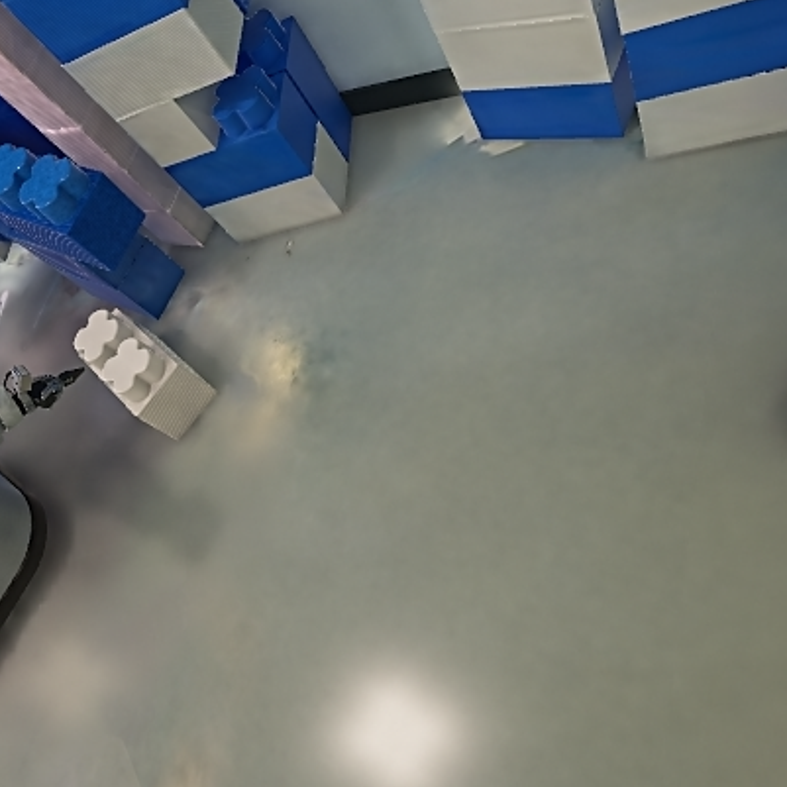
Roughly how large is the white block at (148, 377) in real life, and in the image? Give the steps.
True size ≈ 33.7 cm
Edge pixels: (88, 322), (194, 419)
Apparent size = sqrt((194 - 88)^2 + (419 - 322)^2) = 144 px
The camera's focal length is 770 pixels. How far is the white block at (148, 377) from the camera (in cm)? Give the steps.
Distance = focal length * true size / apparent size = 770 * 33.7 / 144 = 180.2 cm
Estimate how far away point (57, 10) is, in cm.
135.6
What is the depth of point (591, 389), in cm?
137.2
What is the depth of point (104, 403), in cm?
201.0
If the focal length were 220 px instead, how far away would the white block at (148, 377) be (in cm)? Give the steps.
Distance = focal length * true size / apparent size = 220 * 33.7 / 144 = 51.5 cm
